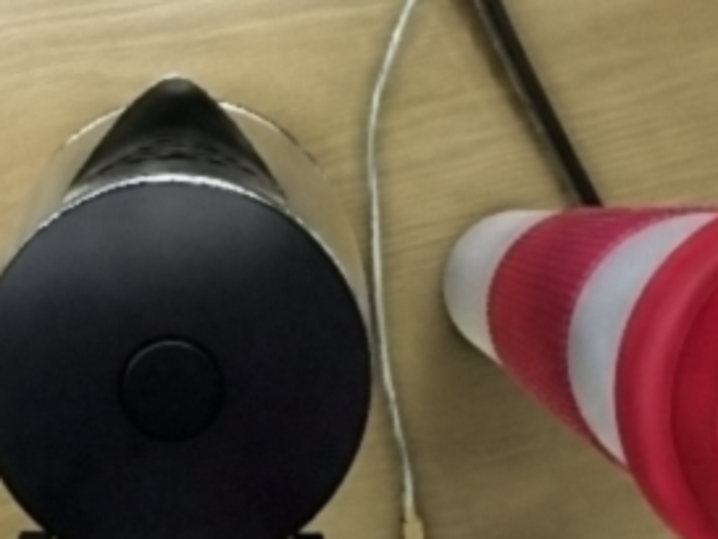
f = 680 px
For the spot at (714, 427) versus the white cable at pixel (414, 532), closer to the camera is the spot at (714, 427).
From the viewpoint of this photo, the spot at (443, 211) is 0.34 m away.
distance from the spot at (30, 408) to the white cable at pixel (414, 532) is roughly 0.26 m
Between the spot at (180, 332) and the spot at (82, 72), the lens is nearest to the spot at (180, 332).
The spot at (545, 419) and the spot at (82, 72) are 0.27 m apart.
